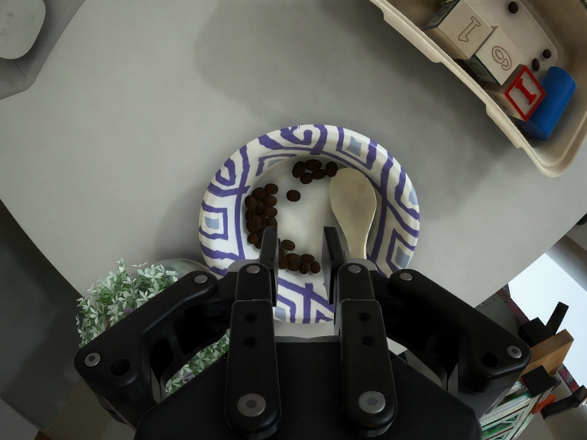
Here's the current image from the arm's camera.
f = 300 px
Say how far the wooden cube at <502, 57> is from the white spoon at <353, 202>. About 15.0 cm, straight-line.
Range to the wooden cube at <502, 57>? The wooden cube at <502, 57> sits about 14.2 cm away.
Say the depth of pixel <19, 112>. I'd say 18.1 cm.
So how far away from us is the white spoon at <353, 202> in this picture? Its depth is about 21.2 cm.
Quick check: how far is pixel <336, 198> from pixel <306, 1>? Somewhere around 14.2 cm.
Not the pixel distance, the real one: how far is pixel <342, 46> from pixel <19, 112>? Best guess: 28.7 cm.
